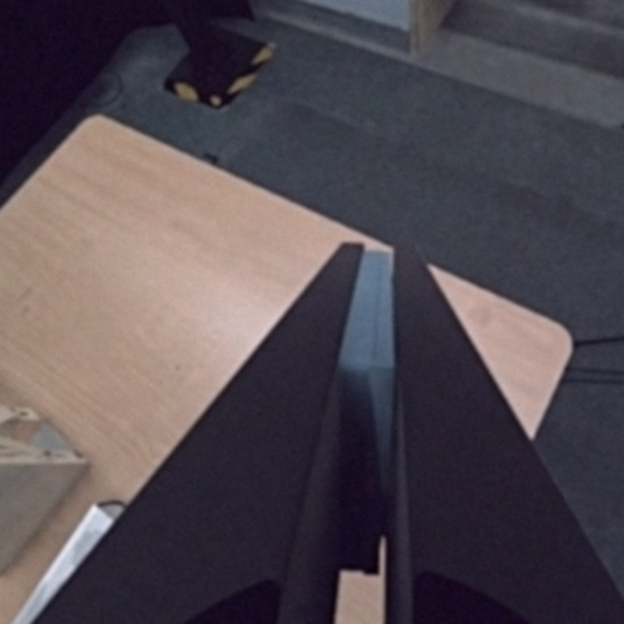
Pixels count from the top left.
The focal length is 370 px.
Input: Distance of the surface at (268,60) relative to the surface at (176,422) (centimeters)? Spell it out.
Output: one hundred fifty-five centimetres
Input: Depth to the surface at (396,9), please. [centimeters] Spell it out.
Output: one hundred twenty-seven centimetres
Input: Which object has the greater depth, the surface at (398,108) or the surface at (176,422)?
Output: the surface at (398,108)
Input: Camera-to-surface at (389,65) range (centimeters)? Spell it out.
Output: one hundred thirty-eight centimetres
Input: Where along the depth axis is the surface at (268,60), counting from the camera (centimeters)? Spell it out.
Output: one hundred fifty-five centimetres
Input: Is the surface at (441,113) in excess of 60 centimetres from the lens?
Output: yes
